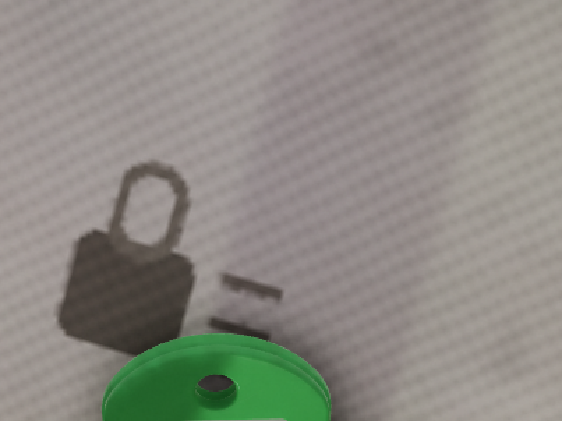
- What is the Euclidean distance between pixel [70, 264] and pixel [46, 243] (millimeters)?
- Estimated: 4 millimeters.
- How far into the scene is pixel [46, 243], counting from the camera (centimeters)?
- It's 10.9 centimeters away.
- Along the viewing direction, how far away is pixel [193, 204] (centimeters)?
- Its depth is about 11.0 centimeters.
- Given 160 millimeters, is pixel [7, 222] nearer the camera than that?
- yep
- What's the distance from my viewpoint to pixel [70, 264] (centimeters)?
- 11.0 centimeters or so.
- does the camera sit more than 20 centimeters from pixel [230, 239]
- nope
